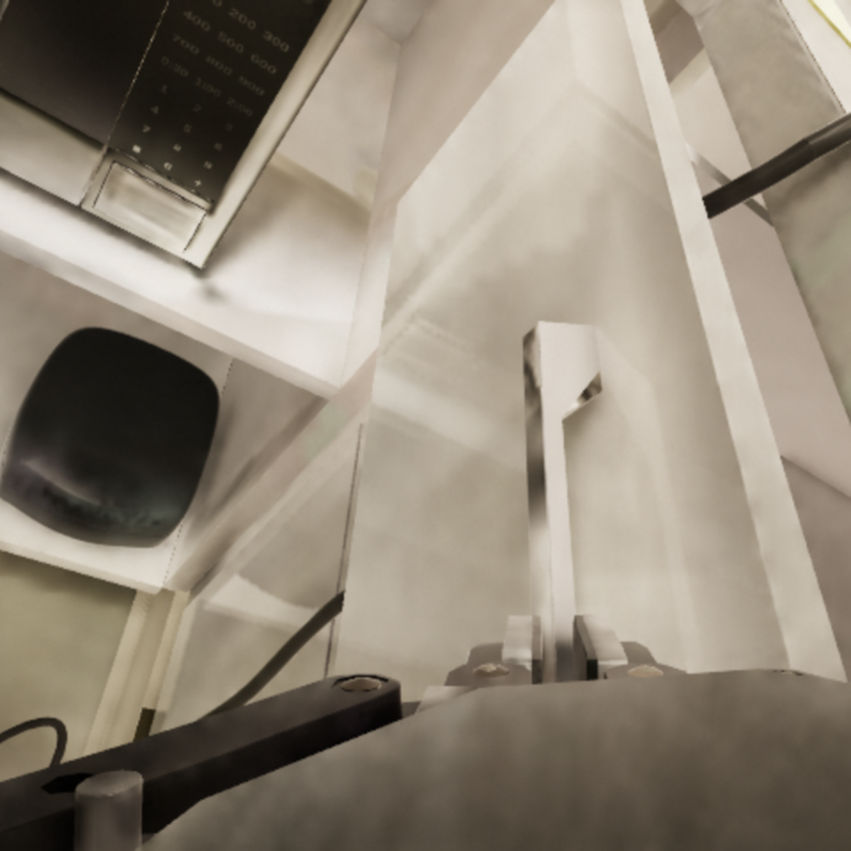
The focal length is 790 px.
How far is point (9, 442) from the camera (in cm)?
79.2
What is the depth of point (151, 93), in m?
0.485
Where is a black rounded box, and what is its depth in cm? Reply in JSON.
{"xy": [103, 389], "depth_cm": 86.3}
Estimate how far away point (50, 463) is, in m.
0.785
